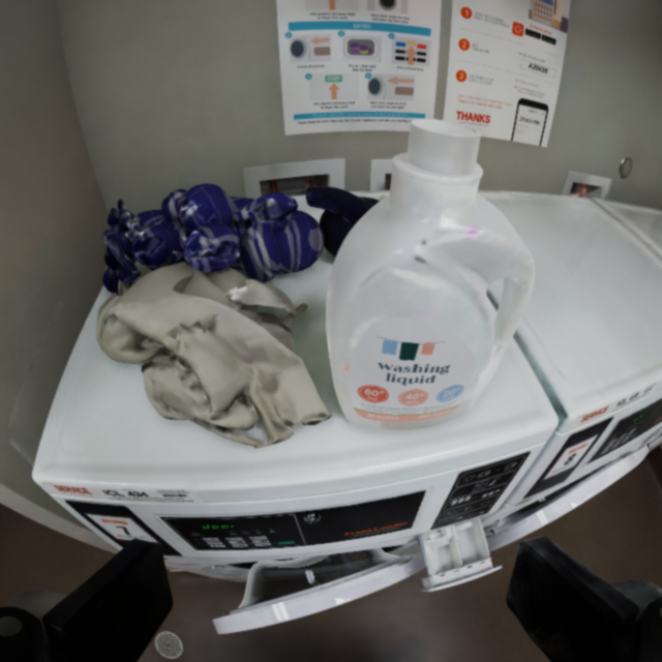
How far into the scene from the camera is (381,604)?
101.7 centimetres

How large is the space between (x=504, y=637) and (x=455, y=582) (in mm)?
1023

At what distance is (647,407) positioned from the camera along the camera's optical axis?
16.70 inches

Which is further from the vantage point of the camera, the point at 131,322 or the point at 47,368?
the point at 47,368

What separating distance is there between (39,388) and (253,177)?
726mm

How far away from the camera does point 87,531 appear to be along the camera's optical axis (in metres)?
0.492

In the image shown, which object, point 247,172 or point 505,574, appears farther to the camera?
point 505,574

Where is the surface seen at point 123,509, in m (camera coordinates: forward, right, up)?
(0.334, -0.260, -0.223)

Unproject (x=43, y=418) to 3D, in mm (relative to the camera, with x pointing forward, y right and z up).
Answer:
(458, -524, -160)

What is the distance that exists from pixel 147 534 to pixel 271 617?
0.276 metres

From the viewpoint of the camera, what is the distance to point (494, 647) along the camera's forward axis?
32.51 inches

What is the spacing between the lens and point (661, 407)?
0.458m

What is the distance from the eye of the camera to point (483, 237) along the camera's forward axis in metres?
0.202

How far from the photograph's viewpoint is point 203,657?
32.69 inches

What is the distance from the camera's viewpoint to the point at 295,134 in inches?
31.04

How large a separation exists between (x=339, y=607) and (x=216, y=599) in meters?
0.488

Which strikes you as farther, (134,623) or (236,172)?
(236,172)
